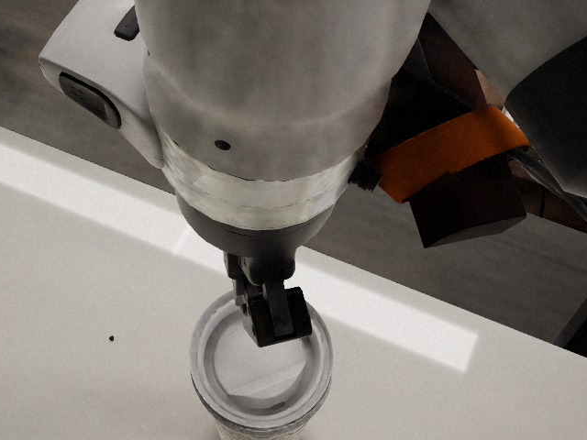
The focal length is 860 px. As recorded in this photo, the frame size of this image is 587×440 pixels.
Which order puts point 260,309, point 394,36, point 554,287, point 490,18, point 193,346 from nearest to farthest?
point 394,36, point 490,18, point 260,309, point 193,346, point 554,287

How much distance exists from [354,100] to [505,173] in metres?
0.130

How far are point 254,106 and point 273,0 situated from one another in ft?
0.154

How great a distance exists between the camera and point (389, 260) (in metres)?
1.734

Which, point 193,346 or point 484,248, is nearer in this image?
point 193,346

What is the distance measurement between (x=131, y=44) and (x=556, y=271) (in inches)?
60.71

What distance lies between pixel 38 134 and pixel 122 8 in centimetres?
161.8

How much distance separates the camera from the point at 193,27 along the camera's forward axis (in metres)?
0.219

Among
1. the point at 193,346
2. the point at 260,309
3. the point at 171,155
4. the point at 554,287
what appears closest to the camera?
the point at 171,155

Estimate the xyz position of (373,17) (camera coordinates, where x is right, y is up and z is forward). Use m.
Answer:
(0.020, 0.050, 0.213)

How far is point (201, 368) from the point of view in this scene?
0.538m

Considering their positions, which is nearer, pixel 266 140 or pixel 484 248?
pixel 266 140

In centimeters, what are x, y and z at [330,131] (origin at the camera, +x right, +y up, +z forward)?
(1.2, 2.8, 27.5)

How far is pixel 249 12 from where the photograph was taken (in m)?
0.204

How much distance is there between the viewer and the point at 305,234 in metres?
0.375

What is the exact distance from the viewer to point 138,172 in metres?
1.826

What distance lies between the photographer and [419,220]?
0.349 m

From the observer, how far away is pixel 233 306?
55.9cm

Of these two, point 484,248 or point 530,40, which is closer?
point 530,40

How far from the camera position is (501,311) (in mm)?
1682

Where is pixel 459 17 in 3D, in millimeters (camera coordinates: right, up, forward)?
(51, 61, 263)

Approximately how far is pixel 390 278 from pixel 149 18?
1504 millimetres

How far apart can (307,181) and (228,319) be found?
28.2cm
